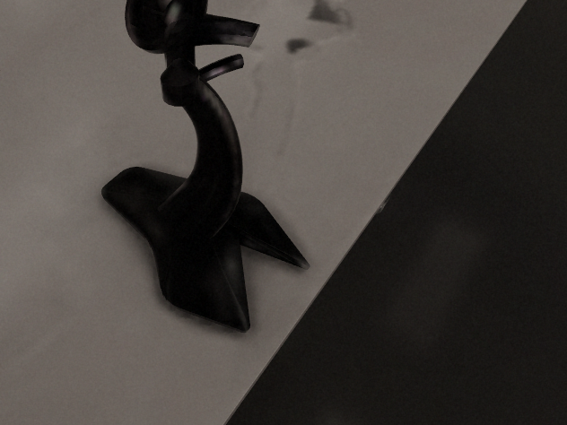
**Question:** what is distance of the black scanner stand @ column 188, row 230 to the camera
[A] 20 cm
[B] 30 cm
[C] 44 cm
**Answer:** B

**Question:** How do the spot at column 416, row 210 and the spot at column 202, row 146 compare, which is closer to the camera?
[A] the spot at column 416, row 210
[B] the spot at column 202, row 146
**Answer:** B

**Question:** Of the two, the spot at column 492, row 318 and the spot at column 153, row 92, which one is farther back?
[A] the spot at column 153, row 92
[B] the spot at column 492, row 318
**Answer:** B

